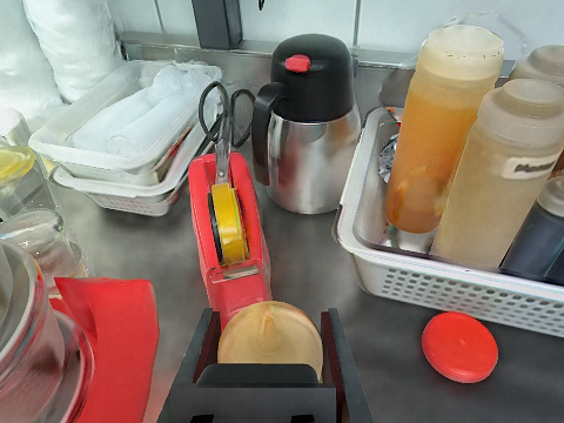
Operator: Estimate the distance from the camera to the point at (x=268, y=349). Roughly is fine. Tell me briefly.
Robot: Maybe 14 cm.
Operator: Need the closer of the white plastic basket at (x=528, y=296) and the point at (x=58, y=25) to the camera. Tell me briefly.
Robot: the white plastic basket at (x=528, y=296)
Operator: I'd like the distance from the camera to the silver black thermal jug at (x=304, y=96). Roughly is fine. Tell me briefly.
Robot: Roughly 41 cm from the viewpoint.
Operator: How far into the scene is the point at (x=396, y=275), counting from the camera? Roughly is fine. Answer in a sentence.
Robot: I'd estimate 36 cm.
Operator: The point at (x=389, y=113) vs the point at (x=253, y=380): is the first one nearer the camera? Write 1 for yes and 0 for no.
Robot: 0
